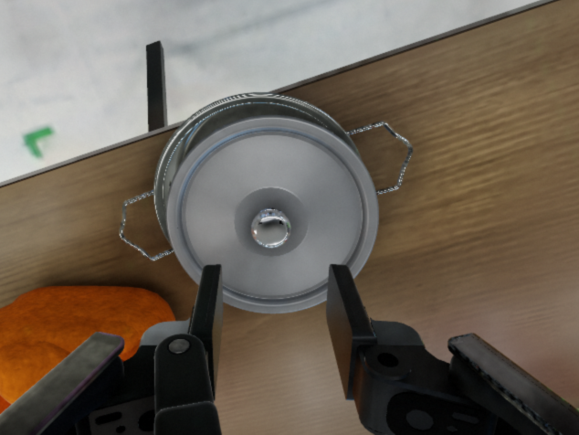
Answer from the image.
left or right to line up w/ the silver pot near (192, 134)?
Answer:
It's left for the silver pot near (192, 134).
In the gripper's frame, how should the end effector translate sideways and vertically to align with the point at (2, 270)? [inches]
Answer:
To center the point at (2, 270) on the tool axis, the gripper moves 6.0 in to the left and 1.9 in down.
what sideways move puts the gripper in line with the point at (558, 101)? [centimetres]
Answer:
14.3 cm to the right to line up with the point at (558, 101).
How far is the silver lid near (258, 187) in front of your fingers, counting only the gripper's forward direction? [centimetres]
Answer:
Roughly 5.5 cm ahead of the tips.
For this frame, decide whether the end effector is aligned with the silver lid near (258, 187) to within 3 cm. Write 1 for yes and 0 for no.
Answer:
1
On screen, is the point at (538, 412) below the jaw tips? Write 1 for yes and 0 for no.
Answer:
1.
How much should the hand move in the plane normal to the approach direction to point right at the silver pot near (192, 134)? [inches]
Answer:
The sideways and vertical offset from the gripper's axis to the silver pot near (192, 134) is 1.5 in to the left and 1.3 in up.
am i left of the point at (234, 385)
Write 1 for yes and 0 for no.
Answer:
0
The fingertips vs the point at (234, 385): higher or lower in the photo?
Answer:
In the photo, the fingertips appear higher than the point at (234, 385).
